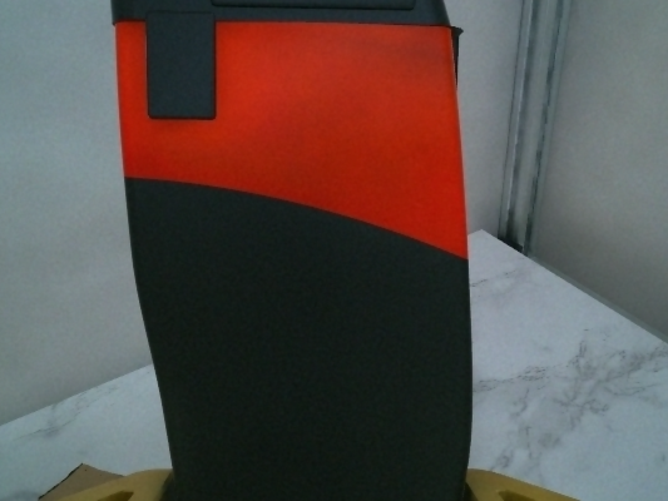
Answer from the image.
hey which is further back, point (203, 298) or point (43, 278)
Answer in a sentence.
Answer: In terms of distance to the camera, between point (203, 298) and point (43, 278) the larger belongs to point (43, 278).
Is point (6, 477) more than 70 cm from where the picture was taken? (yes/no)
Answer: No.
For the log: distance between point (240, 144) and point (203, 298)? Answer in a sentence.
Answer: Measured in 3D, the distance from point (240, 144) to point (203, 298) is 1.8 cm.
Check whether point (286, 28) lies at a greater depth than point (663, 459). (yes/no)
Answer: No.
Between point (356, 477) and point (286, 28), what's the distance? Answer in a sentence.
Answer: The distance from point (356, 477) to point (286, 28) is 5.2 cm.
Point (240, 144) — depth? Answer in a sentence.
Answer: From where the picture was taken, point (240, 144) is about 6.7 cm away.
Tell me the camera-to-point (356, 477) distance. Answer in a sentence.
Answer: The estimated depth of point (356, 477) from the camera is 7.2 cm.
